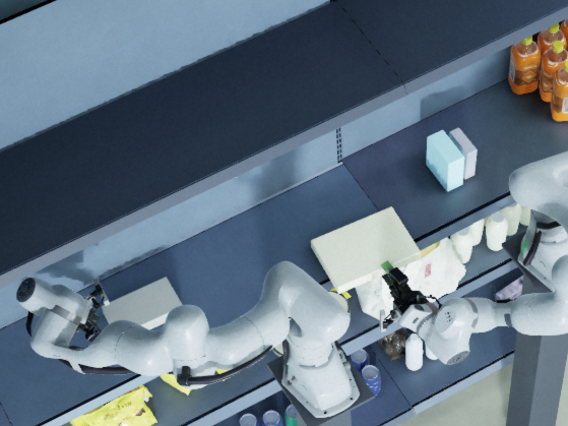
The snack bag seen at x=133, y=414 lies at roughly 4.63 m from the camera.
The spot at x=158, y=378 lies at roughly 4.78 m from the camera.
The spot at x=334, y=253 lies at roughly 4.50 m from the camera.
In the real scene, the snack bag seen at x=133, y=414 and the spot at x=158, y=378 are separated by 0.18 m, point to point.
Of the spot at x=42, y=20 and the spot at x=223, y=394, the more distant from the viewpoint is the spot at x=223, y=394.
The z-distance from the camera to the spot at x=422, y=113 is 4.79 m.
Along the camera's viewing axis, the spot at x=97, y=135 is 3.95 m out.
